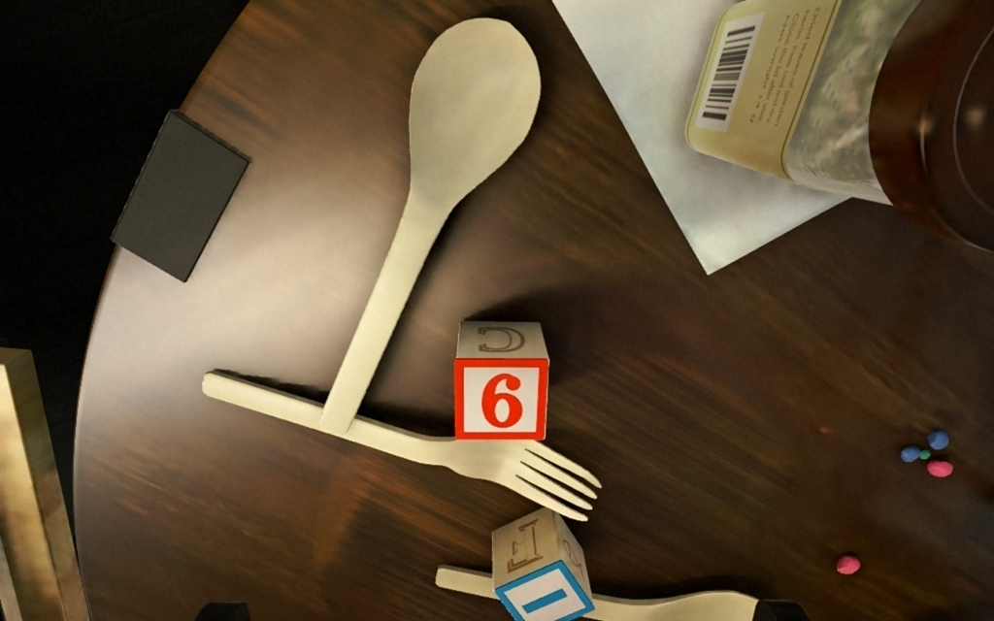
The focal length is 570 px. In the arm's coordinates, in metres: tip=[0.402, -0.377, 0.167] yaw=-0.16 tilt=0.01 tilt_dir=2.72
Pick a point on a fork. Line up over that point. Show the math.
Fork: pixel (483, 466)
Spot straight below the gripper: (501, 394)
Gap right in the picture ≈ -0.006 m
Gap up in the picture ≈ -0.048 m
Picture right, in the arm's axes = (cos(yaw), sin(yaw)) = (cos(-0.16), sin(-0.16)) = (0.987, -0.159)
Picture up, in the arm's axes = (-sin(yaw), cos(yaw)) = (0.159, 0.987)
Move = gap right × picture right + gap up × picture up = -0.006 × (0.987, -0.159) + (-0.048) × (0.159, 0.987) = (-0.014, -0.046) m
New position = tip + move = (0.402, -0.377) + (-0.014, -0.046) = (0.388, -0.423) m
Distance to move = √((-0.014)² + (-0.046)²) = 0.048 m
Lined up to begin with (within 0.02 m)? 0.048 ≥ 0.02, so no
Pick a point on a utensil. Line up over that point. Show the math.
Utensil: pixel (453, 114)
Spot straight below the gripper: (501, 394)
Gap right in the picture ≈ -0.014 m
Gap up in the picture ≈ 0.082 m
Picture right, in the arm's axes = (cos(yaw), sin(yaw)) = (cos(-0.16), sin(-0.16)) = (0.987, -0.159)
Picture up, in the arm's axes = (-sin(yaw), cos(yaw)) = (0.159, 0.987)
Move = gap right × picture right + gap up × picture up = -0.014 × (0.987, -0.159) + 0.082 × (0.159, 0.987) = (-0.001, 0.083) m
New position = tip + move = (0.402, -0.377) + (-0.001, 0.083) = (0.401, -0.294) m
Distance to move = √((-0.001)² + 0.083²) = 0.083 m
Lined up to begin with (within 0.02 m)? 0.083 ≥ 0.02, so no
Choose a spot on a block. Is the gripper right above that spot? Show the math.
Block: pixel (543, 587)
Spot straight below the gripper: (501, 394)
Gap right in the picture ≈ 0.015 m
Gap up in the picture ≈ -0.082 m
Picture right, in the arm's axes = (cos(yaw), sin(yaw)) = (cos(-0.16), sin(-0.16)) = (0.987, -0.159)
Picture up, in the arm's axes = (-sin(yaw), cos(yaw)) = (0.159, 0.987)
Move = gap right × picture right + gap up × picture up = 0.015 × (0.987, -0.159) + (-0.082) × (0.159, 0.987) = (0.002, -0.083) m
New position = tip + move = (0.402, -0.377) + (0.002, -0.083) = (0.404, -0.460) m
Distance to move = √(0.002² + (-0.083)²) = 0.083 m
Lined up (within 0.02 m)? 0.083 ≥ 0.02, so no
